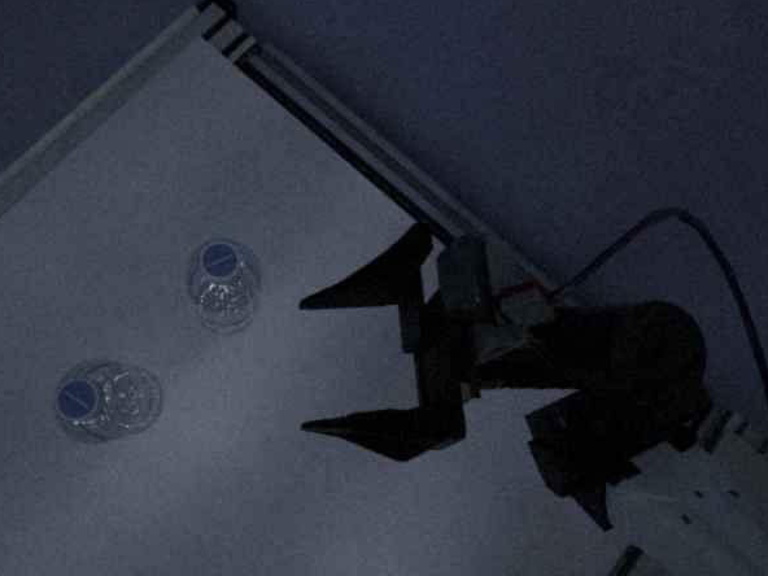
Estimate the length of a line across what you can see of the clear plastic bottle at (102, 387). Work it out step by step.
Real size ≈ 6.5 cm
Endpoints: (93, 357), (118, 439)
Apparent size = √((118 - 93)² + (439 - 357)²) = 86 px
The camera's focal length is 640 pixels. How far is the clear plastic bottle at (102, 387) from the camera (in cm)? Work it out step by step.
Distance = focal length · real size / apparent size = 640 · 6.5 / 86 = 48.4 cm
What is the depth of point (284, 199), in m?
0.693
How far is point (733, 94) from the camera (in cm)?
40.0
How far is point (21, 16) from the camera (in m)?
0.529
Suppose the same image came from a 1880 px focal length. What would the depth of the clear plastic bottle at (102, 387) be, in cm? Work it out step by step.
Distance = focal length · real size / apparent size = 1880 · 6.5 / 86 = 142.1 cm
